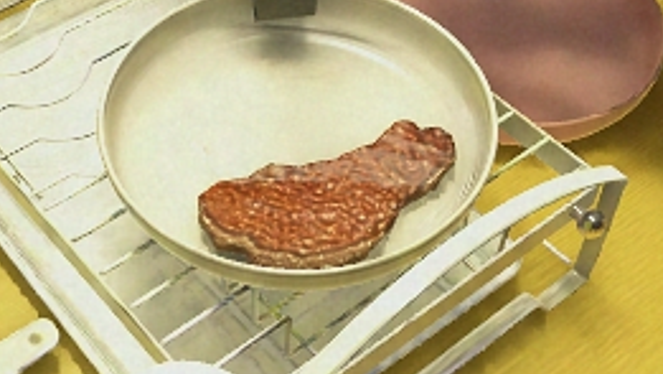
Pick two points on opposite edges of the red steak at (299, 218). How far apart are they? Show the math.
Real size ≈ 13.6 cm
Endpoints: (213, 247), (454, 167)
Size in the image = √((454 - 213)² + (247 - 167)²) = 254 px
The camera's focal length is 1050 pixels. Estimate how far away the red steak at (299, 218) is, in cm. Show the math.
Depth = focal length · real size / size in the image = 1050 · 13.6 / 254 = 56.2 cm
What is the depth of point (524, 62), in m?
0.746
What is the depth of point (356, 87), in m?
0.610
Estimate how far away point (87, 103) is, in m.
0.711
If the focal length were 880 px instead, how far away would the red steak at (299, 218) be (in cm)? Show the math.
Depth = focal length · real size / size in the image = 880 · 13.6 / 254 = 47.1 cm
